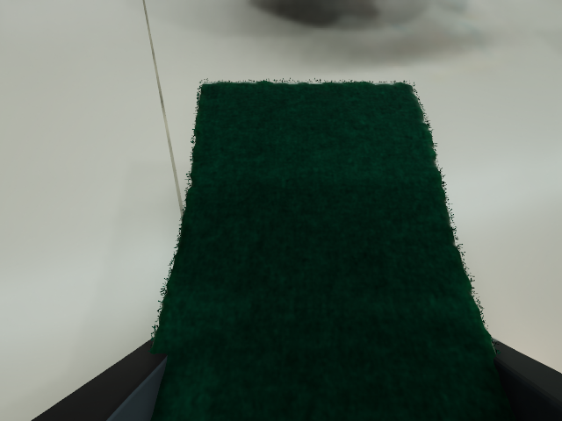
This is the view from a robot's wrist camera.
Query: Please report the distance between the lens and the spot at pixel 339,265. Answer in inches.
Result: Approx. 2.7 inches
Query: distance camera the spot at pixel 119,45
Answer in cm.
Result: Approx. 17.1 centimetres
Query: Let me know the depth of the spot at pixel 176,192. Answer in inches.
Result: Approx. 4.9 inches
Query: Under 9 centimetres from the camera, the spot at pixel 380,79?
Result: No
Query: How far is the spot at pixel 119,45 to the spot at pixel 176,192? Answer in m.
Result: Approx. 0.106 metres
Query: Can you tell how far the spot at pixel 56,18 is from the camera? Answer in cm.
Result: Approx. 17.8 centimetres
